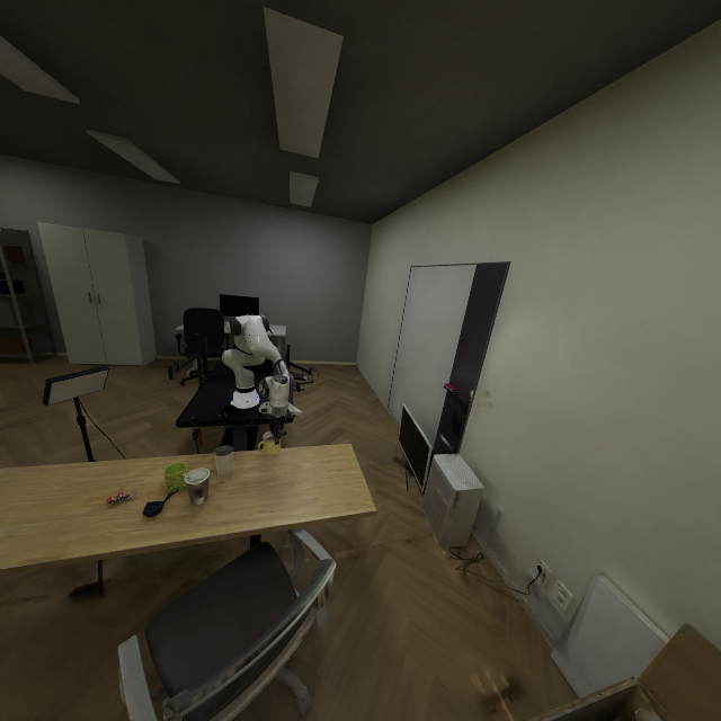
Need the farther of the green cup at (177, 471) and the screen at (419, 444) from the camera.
the screen
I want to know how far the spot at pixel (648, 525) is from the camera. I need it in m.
1.00 m
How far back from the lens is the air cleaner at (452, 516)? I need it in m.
1.68 m
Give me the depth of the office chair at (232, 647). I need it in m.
0.87 m
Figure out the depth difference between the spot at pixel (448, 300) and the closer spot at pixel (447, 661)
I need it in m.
1.05 m
